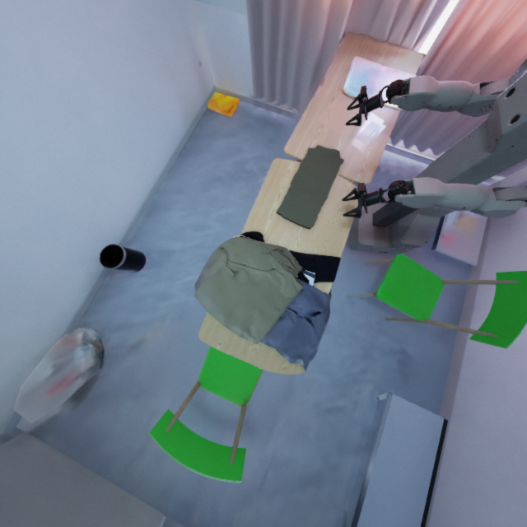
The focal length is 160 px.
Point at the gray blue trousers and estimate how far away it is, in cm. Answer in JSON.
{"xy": [313, 311], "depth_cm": 84.9}
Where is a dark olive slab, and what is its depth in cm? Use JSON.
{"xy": [311, 177], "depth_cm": 103.1}
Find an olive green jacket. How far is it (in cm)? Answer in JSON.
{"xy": [266, 271], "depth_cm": 83.3}
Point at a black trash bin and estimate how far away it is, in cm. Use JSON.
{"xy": [125, 258], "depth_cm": 146.8}
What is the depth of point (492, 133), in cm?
67.3
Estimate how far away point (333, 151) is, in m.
1.055
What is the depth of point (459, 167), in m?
0.803
